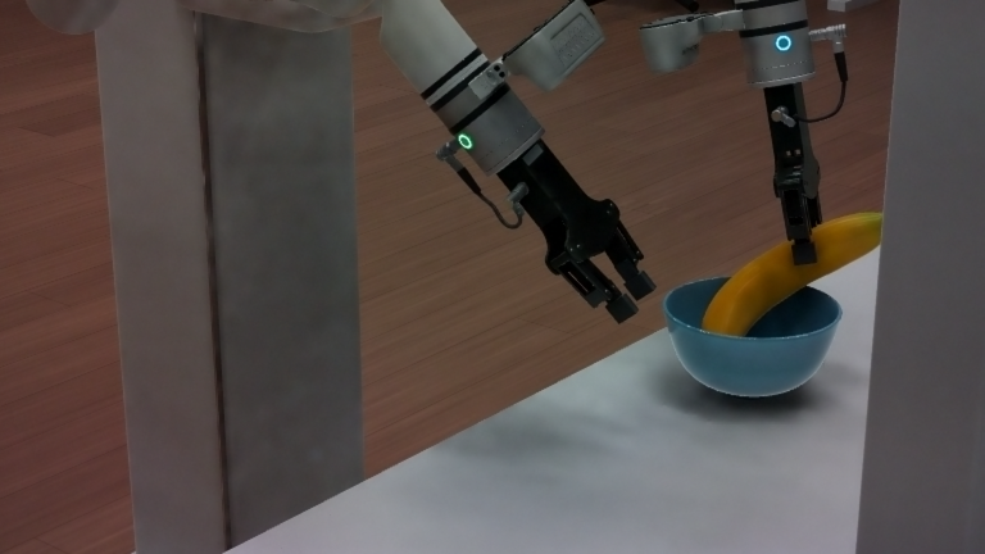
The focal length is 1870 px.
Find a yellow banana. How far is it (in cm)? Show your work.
Location: (777, 277)
Edge pixels: (776, 247), (802, 287)
Span in pixels = √((802 − 776)² + (287 − 247)²) = 48 px
True span ≈ 4.1 cm
Distance from the camera = focal length × true span / span in pixels = 1870 × 4.1 / 48 = 159.7 cm
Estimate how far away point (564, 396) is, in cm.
157.7
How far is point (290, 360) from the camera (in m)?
1.889
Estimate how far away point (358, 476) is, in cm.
201.6
